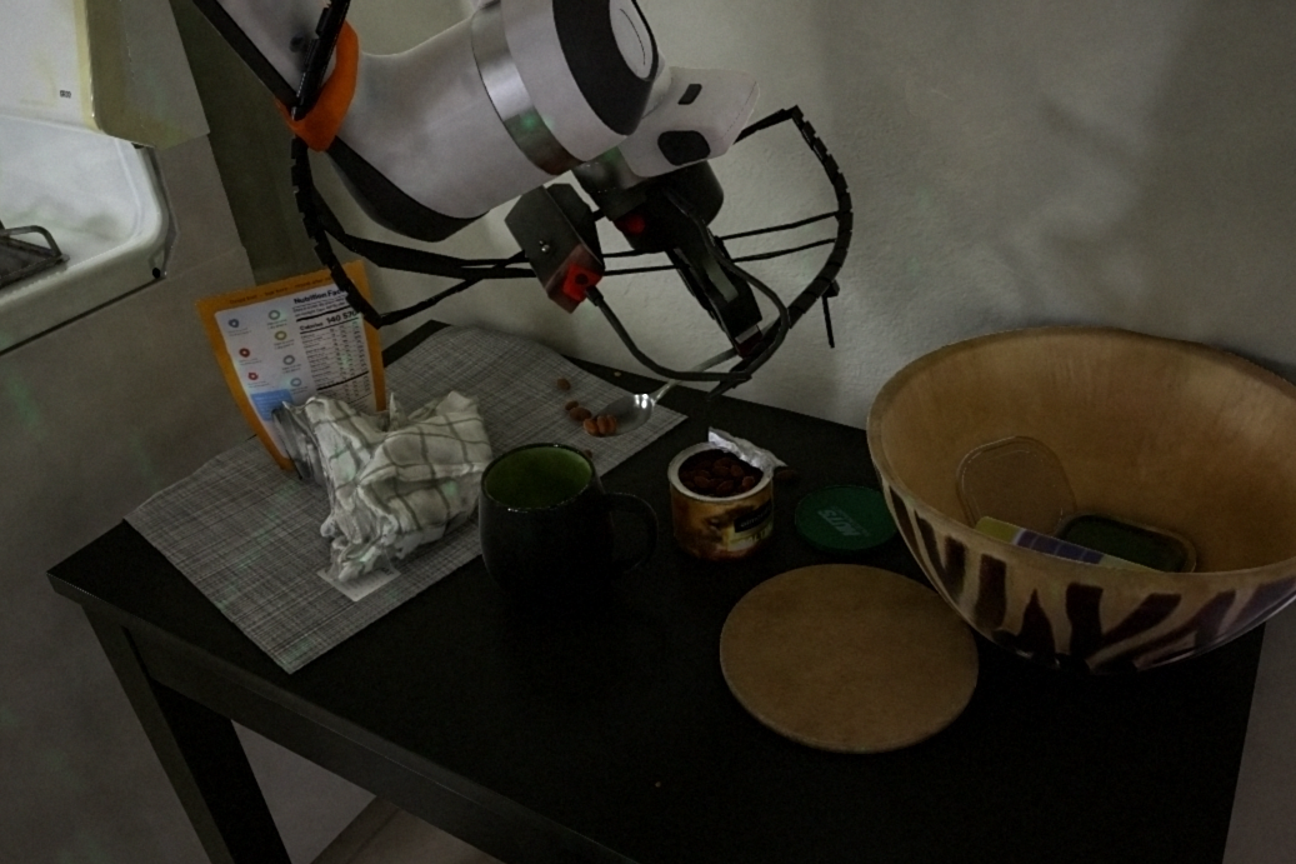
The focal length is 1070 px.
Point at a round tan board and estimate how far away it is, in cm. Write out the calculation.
Pixel: (900, 675)
Endpoints: (719, 658), (978, 658)
Size in the image = 978 − 719 = 259 px
Actual size ≈ 18.2 cm
Depth = focal length × actual size / size in the image = 1070 × 18.2 / 259 = 75.2 cm
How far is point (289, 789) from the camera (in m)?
1.434
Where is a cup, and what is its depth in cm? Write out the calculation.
Pixel: (543, 562)
Endpoints: (519, 446), (597, 589)
Size in the image = √((597 − 519)² + (589 − 446)²) = 163 px
Actual size ≈ 12.6 cm
Depth = focal length × actual size / size in the image = 1070 × 12.6 / 163 = 82.7 cm
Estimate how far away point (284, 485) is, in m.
1.004
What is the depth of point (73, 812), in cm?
115.5
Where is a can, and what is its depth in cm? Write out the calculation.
Pixel: (724, 532)
Endpoints: (708, 561), (734, 437)
Size in the image = √((734 − 708)² + (561 − 437)²) = 127 px
Actual size ≈ 10.7 cm
Depth = focal length × actual size / size in the image = 1070 × 10.7 / 127 = 90.1 cm
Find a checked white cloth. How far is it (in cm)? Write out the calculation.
Pixel: (410, 459)
Endpoints: (327, 488), (488, 438)
Size in the image = √((488 − 327)² + (488 − 438)²) = 169 px
Actual size ≈ 14.7 cm
Depth = focal length × actual size / size in the image = 1070 × 14.7 / 169 = 93.1 cm
